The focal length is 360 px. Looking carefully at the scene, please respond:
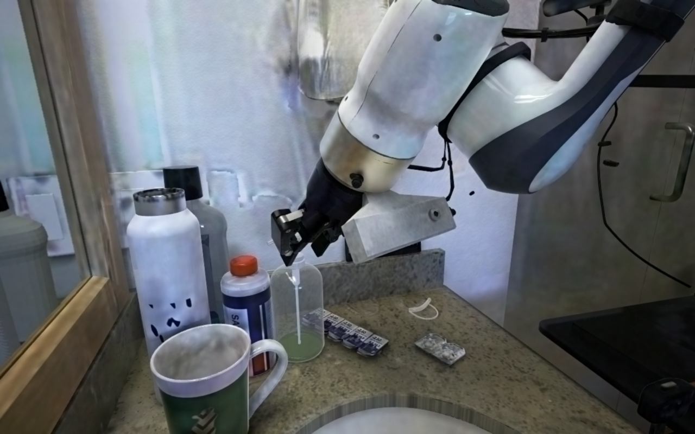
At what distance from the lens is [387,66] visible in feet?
0.860

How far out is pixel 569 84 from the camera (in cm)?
26.5

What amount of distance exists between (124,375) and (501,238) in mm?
698

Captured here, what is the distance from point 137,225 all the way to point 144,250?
0.088 ft

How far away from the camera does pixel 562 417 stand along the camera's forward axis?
397 mm

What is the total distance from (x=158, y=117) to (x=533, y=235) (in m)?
0.823

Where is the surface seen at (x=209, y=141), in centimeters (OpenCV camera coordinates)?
(-20.9, -11.4, 53.9)

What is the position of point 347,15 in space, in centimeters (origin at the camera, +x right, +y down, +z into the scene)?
(0.0, -26.1, 46.0)

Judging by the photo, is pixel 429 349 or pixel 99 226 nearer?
pixel 99 226

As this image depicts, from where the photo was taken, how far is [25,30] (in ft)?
1.117

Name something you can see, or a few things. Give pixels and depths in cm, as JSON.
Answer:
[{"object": "white tall bottle", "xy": [161, 282], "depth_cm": 37.3}, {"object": "mug", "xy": [207, 359], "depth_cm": 39.2}, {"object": "blister strip", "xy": [366, 348], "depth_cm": 50.7}]

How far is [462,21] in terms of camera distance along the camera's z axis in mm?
233

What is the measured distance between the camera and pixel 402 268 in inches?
26.47

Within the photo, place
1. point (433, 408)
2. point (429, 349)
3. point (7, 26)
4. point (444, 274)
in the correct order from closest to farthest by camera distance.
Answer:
point (7, 26)
point (433, 408)
point (429, 349)
point (444, 274)

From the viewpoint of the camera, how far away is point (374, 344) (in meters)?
0.515

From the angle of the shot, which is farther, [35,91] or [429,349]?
[429,349]

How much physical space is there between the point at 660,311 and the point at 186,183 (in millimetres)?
771

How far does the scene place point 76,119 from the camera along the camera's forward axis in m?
0.399
